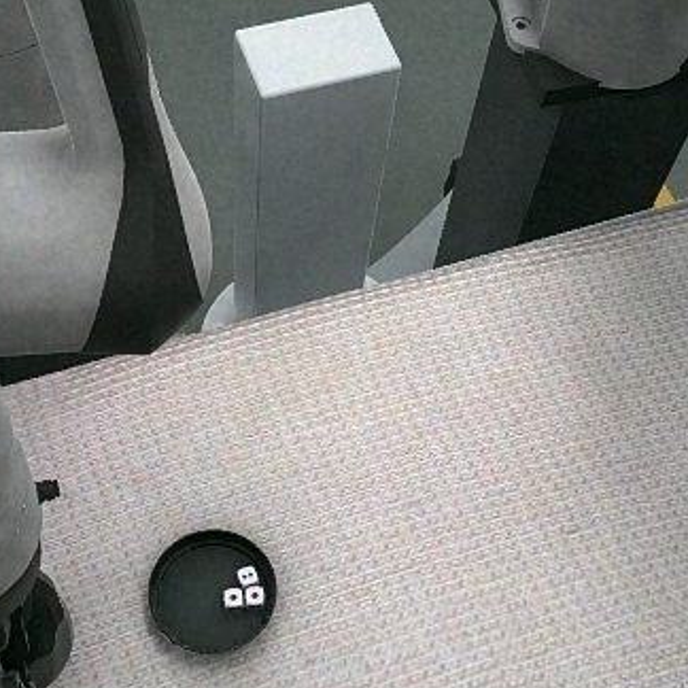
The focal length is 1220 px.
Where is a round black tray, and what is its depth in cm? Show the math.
Position in the image: (190, 618)
Edges: (213, 528), (213, 658)
Size in the image = 658 - 528 = 130 px
Real size ~ 8.5 cm
Depth = focal length * real size / size in the image = 1220 * 8.5 / 130 = 79.8 cm
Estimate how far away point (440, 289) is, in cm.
91.3
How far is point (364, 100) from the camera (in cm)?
100.4
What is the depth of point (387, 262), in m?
1.586
